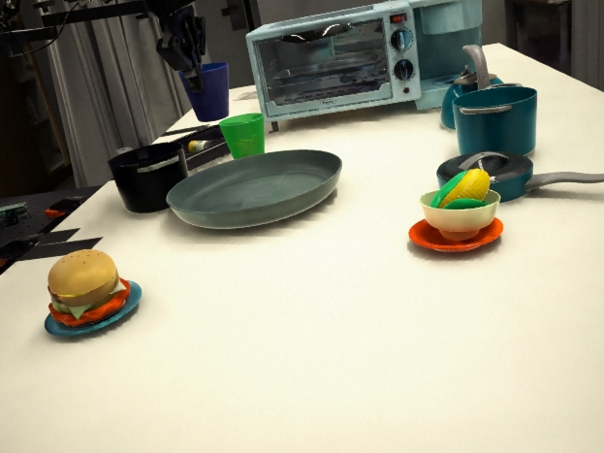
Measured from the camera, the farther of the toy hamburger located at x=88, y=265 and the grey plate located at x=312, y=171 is the grey plate.
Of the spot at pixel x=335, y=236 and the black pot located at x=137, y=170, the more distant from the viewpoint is the black pot located at x=137, y=170.
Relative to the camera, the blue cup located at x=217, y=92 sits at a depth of 91.9 cm.
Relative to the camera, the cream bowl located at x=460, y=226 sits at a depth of 59.9 cm.
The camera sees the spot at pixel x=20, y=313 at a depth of 65.8 cm.
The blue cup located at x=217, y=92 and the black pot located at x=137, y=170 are 17.5 cm apart.
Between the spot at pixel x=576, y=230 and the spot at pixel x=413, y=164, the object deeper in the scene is the spot at pixel x=413, y=164.
